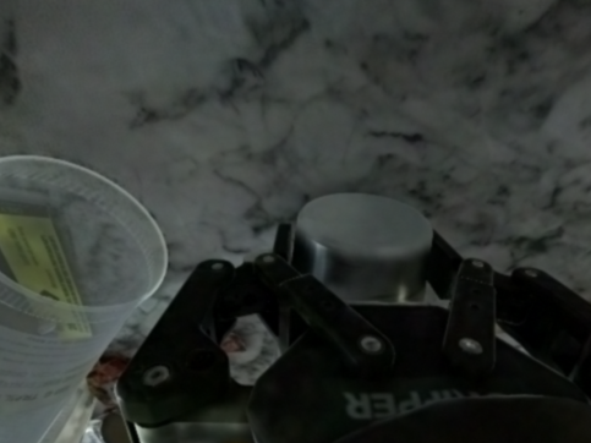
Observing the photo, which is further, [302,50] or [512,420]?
[302,50]

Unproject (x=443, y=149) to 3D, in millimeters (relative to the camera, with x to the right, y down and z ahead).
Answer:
(88, -41, 169)

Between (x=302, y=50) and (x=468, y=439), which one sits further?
(x=302, y=50)

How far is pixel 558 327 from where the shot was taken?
3.63 inches

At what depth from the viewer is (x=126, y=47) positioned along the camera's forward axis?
150 mm

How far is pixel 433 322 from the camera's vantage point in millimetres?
86

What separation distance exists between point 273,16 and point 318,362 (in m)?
0.146

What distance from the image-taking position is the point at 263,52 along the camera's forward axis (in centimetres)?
14.9

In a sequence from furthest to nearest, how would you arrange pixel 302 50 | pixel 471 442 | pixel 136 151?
pixel 136 151, pixel 302 50, pixel 471 442

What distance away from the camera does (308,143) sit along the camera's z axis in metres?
0.170

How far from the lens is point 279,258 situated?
0.382 ft

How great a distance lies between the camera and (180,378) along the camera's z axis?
0.219ft

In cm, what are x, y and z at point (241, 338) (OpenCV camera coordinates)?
(-4.3, 10.1, 25.2)

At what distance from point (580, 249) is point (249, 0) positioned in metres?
0.267

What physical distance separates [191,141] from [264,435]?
5.89 inches

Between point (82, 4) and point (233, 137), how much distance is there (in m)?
0.080

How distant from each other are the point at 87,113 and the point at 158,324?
0.135 meters

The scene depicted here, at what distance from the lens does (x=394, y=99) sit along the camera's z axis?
0.157 meters

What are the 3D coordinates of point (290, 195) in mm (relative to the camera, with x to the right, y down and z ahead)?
(-1, -15, 186)

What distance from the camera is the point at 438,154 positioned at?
171 millimetres

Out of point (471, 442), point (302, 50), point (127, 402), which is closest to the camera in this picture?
point (471, 442)

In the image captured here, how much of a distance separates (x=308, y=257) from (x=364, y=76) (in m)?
0.096
